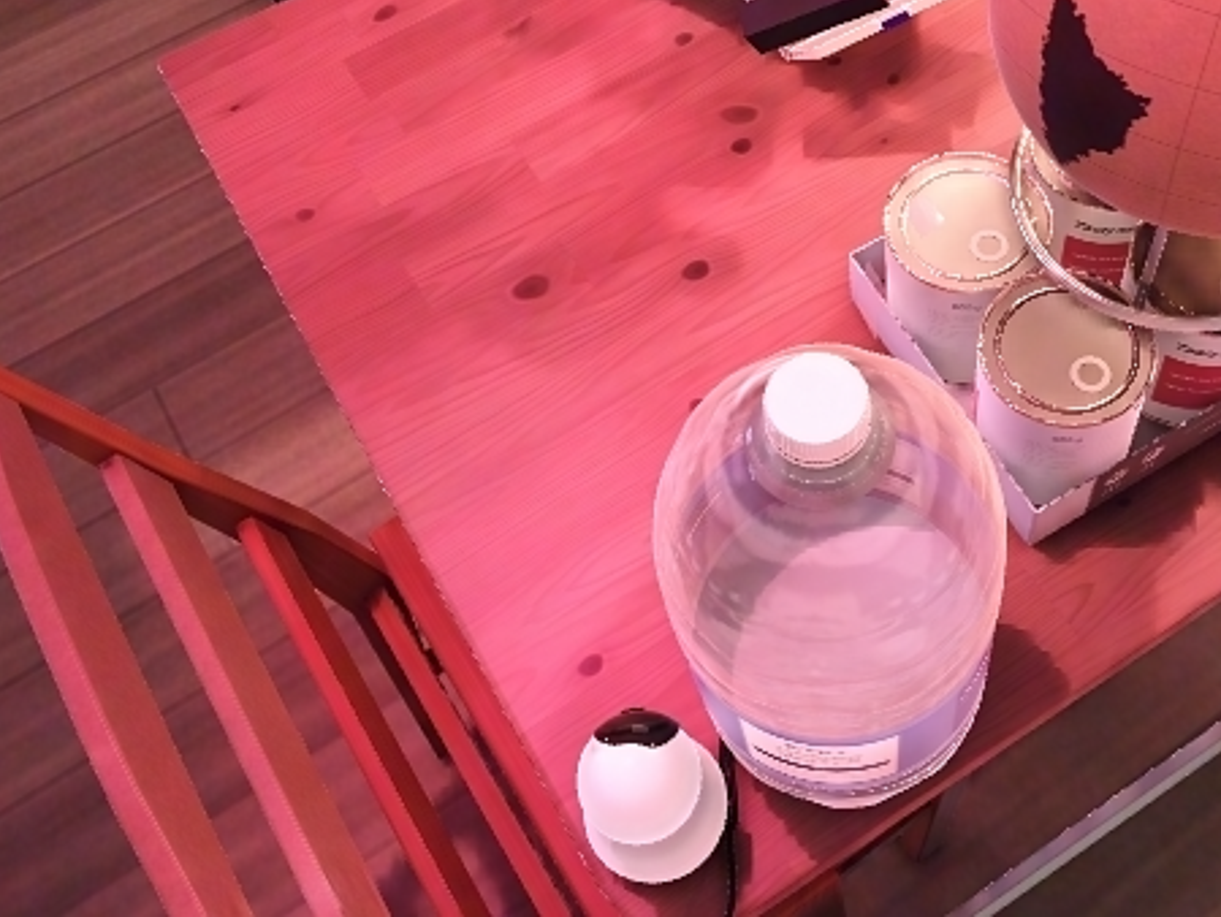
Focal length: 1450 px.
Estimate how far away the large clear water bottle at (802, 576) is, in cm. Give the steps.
Actual span ~ 14.3 cm
Edges: (656, 576), (1003, 576)
Span in pixels = 1003 - 656 = 347 px
Distance from the camera = focal length * actual span / span in pixels = 1450 * 14.3 / 347 = 59.8 cm
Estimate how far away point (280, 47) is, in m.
1.088
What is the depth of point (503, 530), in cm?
87.7
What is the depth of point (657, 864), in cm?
73.8
